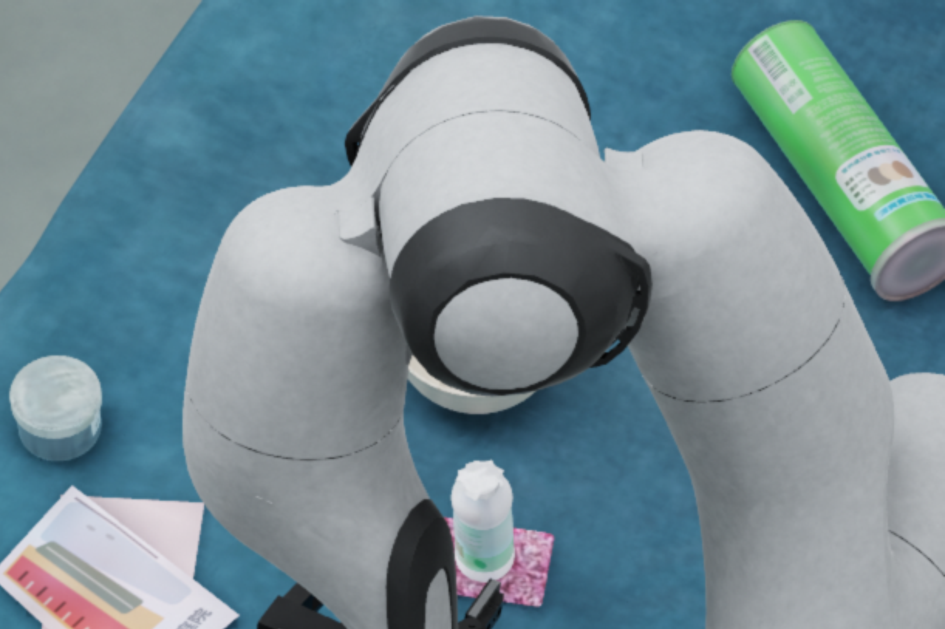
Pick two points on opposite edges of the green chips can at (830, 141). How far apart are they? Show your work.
True size ≈ 6.4 cm
Opposite edges: (795, 167), (873, 111)
Apparent size = √((873 - 795)² + (167 - 111)²) = 96 px
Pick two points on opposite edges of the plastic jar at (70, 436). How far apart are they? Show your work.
True size ≈ 5.0 cm
Opposite edges: (23, 444), (100, 432)
Apparent size = √((100 - 23)² + (444 - 432)²) = 78 px
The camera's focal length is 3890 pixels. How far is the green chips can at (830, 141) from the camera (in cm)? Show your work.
Depth = focal length × true size / apparent size = 3890 × 6.4 / 96 = 259.3 cm
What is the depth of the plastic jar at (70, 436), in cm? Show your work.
Depth = focal length × true size / apparent size = 3890 × 5.0 / 78 = 249.4 cm
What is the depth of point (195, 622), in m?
2.433
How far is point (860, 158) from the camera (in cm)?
255.8
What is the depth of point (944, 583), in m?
2.008
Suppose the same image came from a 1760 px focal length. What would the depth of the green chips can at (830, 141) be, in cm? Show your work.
Depth = focal length × true size / apparent size = 1760 × 6.4 / 96 = 117.3 cm
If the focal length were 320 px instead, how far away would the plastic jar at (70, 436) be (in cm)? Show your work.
Depth = focal length × true size / apparent size = 320 × 5.0 / 78 = 20.5 cm
